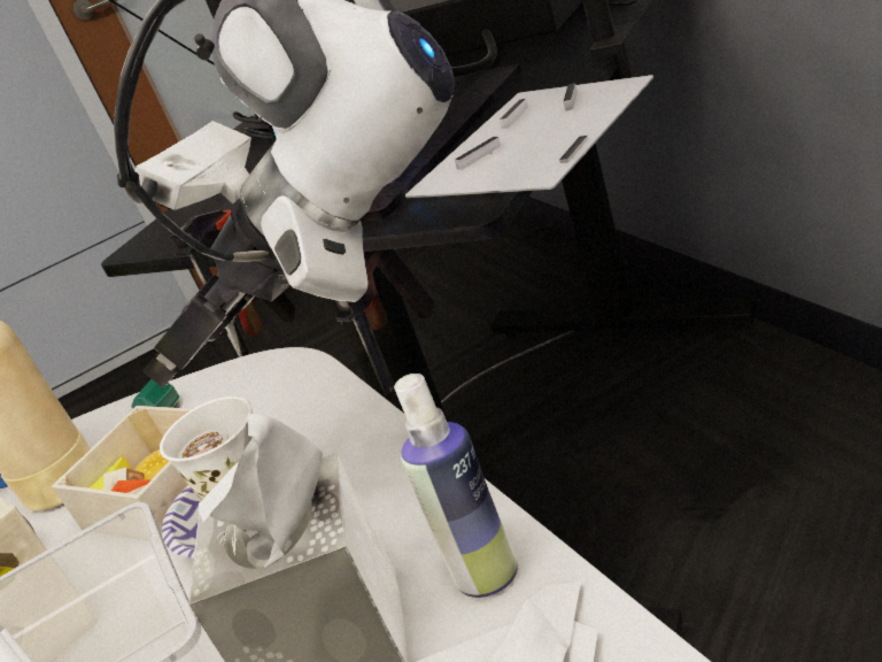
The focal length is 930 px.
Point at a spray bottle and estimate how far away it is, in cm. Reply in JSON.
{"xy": [471, 563], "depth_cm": 69.6}
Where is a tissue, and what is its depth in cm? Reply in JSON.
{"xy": [258, 492], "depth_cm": 61.2}
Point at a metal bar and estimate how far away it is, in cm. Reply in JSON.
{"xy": [494, 141], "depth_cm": 111.0}
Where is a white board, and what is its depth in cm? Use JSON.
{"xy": [596, 102], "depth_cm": 114.0}
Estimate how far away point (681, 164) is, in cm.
209.6
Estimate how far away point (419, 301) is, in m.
1.16
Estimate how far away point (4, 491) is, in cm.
110.3
